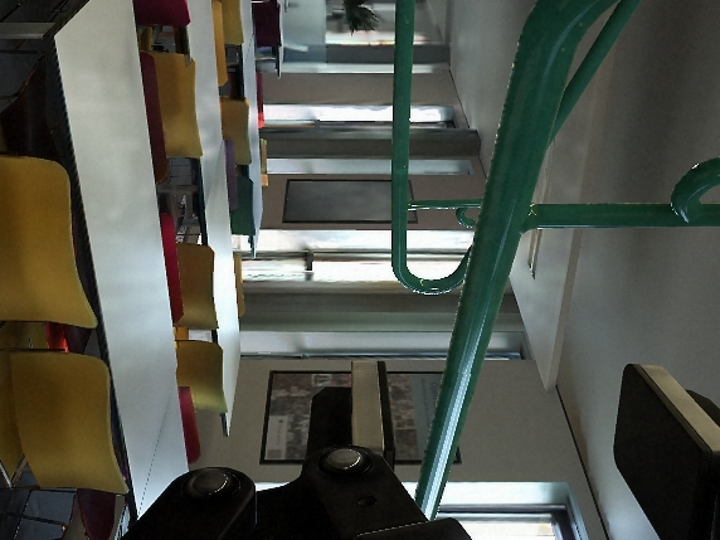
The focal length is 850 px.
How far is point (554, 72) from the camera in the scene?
0.417 feet

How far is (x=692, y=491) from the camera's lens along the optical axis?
13.0 centimetres

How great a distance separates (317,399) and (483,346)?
55 mm

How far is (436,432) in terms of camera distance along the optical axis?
0.761 ft

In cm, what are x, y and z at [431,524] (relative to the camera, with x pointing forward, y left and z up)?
(9.7, -0.8, -2.9)

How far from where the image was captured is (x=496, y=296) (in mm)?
175

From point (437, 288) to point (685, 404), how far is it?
0.34 meters

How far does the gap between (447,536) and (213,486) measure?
3.3cm

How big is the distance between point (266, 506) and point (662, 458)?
0.07 meters

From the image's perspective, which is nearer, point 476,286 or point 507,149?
point 507,149

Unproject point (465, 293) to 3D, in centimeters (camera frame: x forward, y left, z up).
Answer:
(17.9, -2.2, -0.5)

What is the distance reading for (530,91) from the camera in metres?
0.13

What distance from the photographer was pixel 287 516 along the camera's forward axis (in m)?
0.12

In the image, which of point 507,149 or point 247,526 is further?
point 507,149

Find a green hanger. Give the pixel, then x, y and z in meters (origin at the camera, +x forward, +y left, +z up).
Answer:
[533, 101], at (0.132, -0.027, 0.026)

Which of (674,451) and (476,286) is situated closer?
(674,451)

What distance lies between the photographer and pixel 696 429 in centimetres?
13.4

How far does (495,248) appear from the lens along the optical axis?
0.16m
